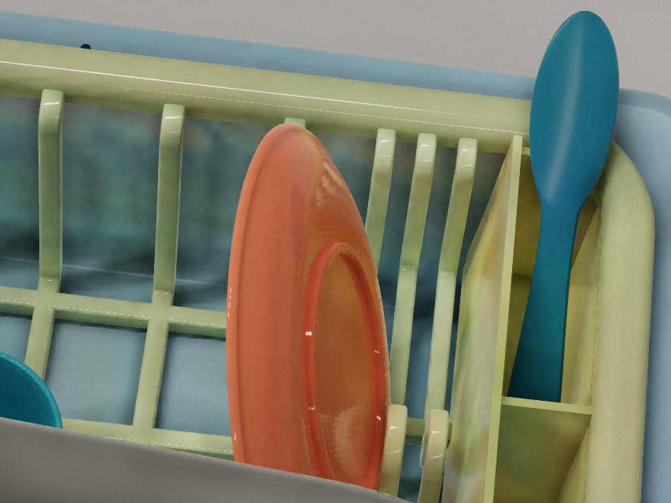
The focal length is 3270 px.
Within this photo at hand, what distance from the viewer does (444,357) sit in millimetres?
685

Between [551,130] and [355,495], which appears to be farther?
[551,130]

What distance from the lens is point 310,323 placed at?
60.8cm

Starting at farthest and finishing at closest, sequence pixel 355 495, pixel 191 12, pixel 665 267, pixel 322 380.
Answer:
pixel 191 12 → pixel 665 267 → pixel 322 380 → pixel 355 495

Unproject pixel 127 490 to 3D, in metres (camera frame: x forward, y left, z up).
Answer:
(0.427, 0.027, -0.031)

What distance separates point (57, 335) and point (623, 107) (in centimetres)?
13.2

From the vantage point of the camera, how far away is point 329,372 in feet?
2.040

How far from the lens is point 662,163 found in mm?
672

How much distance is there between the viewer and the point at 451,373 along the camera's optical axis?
0.709m

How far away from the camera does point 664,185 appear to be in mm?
669

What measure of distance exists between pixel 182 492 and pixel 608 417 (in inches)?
8.38

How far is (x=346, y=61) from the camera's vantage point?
680 mm

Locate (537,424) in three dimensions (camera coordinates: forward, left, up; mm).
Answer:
(639, -39, -34)

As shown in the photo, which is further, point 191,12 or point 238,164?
point 191,12

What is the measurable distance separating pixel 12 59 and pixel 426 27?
0.558 ft

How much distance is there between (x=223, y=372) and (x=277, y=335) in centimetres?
11.2

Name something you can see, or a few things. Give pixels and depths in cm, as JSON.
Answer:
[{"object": "blue utensil", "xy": [575, 131], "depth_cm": 66.2}]

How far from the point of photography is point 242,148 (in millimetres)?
683
